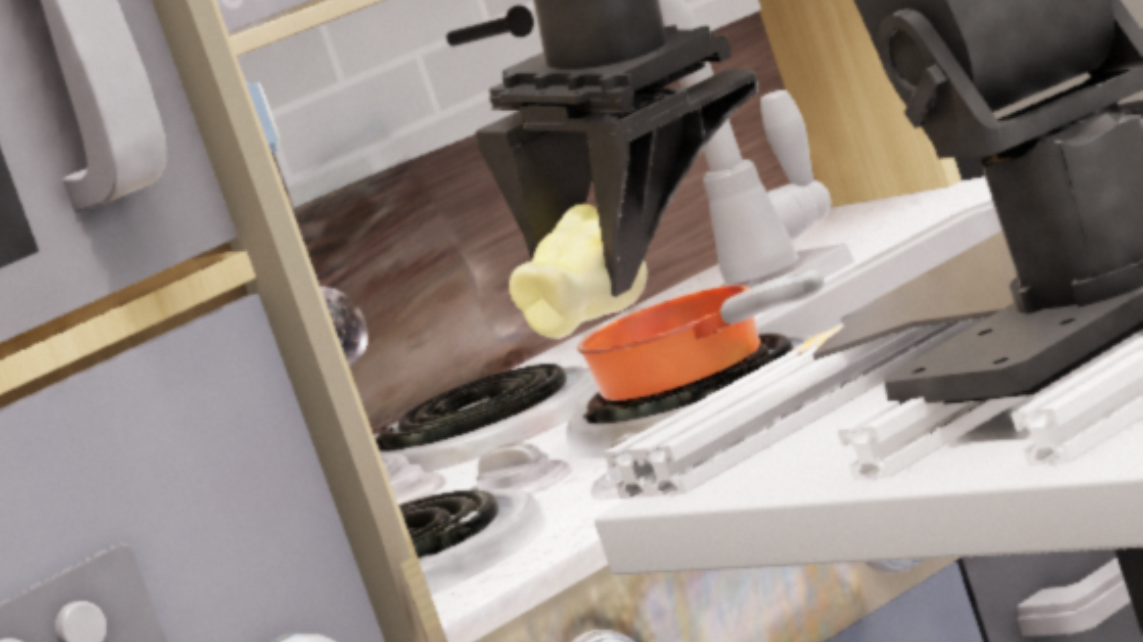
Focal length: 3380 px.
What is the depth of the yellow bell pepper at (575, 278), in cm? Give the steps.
True size: about 4.7 cm
Edge pixels: (527, 321), (602, 255)
Size in pixels = sqrt((602 - 527)^2 + (321 - 255)^2) = 100 px
Distance from the camera = focal length * true size / size in pixels = 3380 * 4.7 / 100 = 158.9 cm
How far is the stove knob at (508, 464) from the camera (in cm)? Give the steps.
True size: about 3.6 cm
Edge pixels: (476, 475), (545, 452)
Size in pixels = sqrt((545 - 476)^2 + (475 - 452)^2) = 73 px
Distance from the camera = focal length * true size / size in pixels = 3380 * 3.6 / 73 = 166.7 cm
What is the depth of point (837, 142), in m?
2.06
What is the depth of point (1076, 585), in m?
1.60
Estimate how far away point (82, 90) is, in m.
1.27
